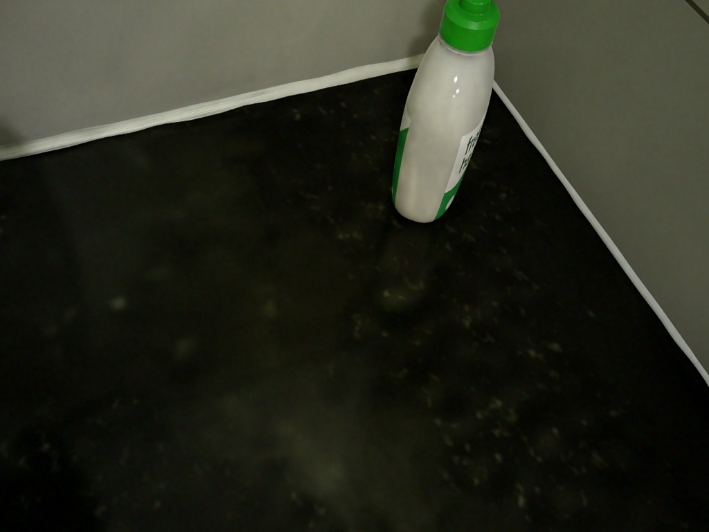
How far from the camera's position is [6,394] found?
38.7 cm

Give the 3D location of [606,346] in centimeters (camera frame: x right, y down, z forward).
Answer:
(15.3, 4.9, 43.8)

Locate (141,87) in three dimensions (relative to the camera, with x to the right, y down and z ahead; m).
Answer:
(-0.141, -0.118, 0.478)

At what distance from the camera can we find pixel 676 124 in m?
0.40

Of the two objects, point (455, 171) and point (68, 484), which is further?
point (455, 171)

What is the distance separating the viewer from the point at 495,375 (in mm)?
420

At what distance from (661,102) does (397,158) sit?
0.15 m

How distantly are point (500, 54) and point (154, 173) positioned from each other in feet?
0.88

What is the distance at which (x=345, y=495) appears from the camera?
0.37 metres

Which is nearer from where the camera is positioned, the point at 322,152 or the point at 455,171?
the point at 455,171

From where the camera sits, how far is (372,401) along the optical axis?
1.326 feet

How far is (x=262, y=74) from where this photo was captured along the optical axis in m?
0.51

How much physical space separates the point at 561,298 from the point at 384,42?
22.8 cm

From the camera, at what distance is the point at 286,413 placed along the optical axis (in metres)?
0.40

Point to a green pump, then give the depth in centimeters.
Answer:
[477, 21], 36.3 centimeters

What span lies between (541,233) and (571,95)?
92 millimetres

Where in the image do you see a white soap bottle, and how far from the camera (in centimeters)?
(433, 106), 38.9 centimeters

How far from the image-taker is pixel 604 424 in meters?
0.41

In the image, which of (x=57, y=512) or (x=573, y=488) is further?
(x=573, y=488)
